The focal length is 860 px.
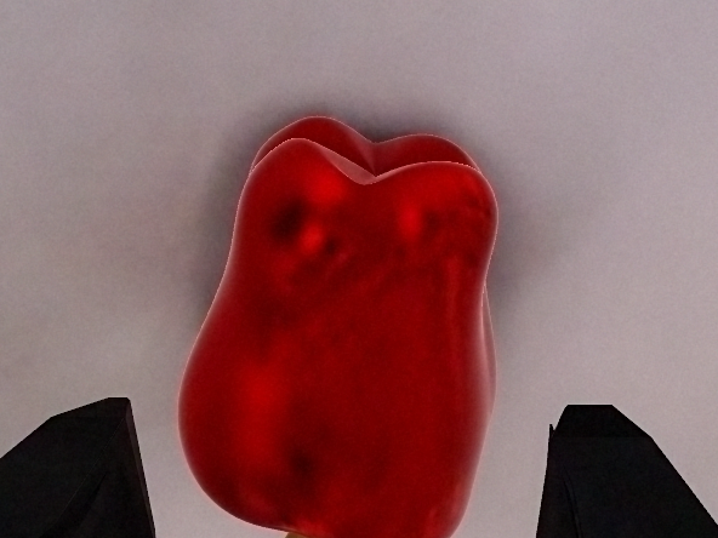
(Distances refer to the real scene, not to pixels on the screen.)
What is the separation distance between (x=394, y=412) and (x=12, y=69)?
8.0cm

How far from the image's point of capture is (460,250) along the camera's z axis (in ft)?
0.365

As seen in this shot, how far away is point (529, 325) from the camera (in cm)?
15.8

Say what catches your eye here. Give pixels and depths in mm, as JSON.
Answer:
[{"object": "red bell pepper", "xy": [329, 362], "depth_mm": 113}]

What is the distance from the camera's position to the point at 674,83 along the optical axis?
0.438ft

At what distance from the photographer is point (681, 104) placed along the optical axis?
0.135 metres

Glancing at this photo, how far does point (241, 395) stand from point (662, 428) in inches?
3.72

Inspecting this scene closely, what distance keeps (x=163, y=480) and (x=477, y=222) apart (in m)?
0.103

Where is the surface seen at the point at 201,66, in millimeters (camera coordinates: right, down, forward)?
(-24, -31, 135)

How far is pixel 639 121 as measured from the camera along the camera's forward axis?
0.137 m

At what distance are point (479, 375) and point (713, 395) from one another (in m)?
0.067

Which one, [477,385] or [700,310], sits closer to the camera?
[477,385]

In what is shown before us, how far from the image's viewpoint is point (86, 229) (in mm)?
150

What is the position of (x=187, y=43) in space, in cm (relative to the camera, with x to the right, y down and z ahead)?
(-2.6, -3.4, 13.3)

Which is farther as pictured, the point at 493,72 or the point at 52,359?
the point at 52,359

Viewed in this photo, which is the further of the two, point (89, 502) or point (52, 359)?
point (52, 359)

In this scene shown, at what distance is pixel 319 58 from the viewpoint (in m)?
0.133

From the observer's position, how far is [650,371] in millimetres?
163
